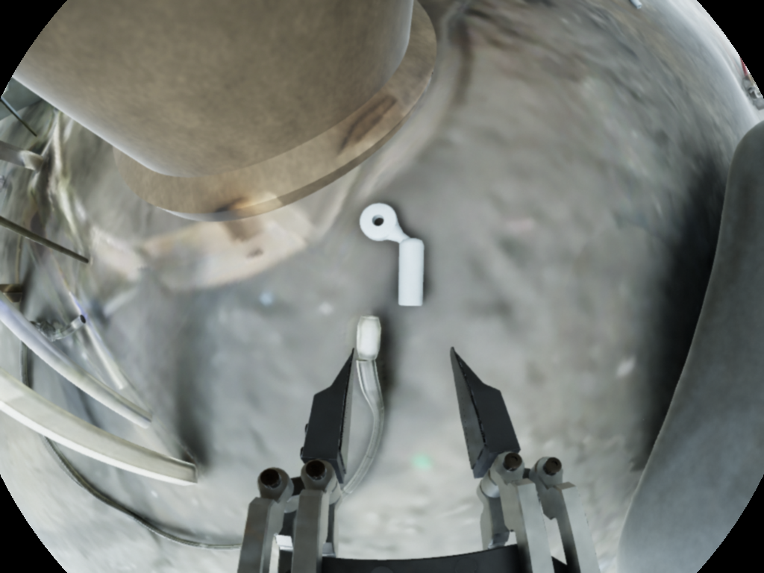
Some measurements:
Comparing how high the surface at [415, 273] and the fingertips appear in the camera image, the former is higher.
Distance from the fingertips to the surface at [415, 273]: 5.2 centimeters.
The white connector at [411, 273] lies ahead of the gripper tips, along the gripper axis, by 4.9 centimeters.
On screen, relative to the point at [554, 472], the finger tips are higher.
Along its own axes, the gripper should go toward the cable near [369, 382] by 1.7 centimeters left and 3.9 centimeters down.
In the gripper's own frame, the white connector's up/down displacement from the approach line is 1.5 centimeters up.
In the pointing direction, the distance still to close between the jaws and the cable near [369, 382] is 1.6 centimeters.
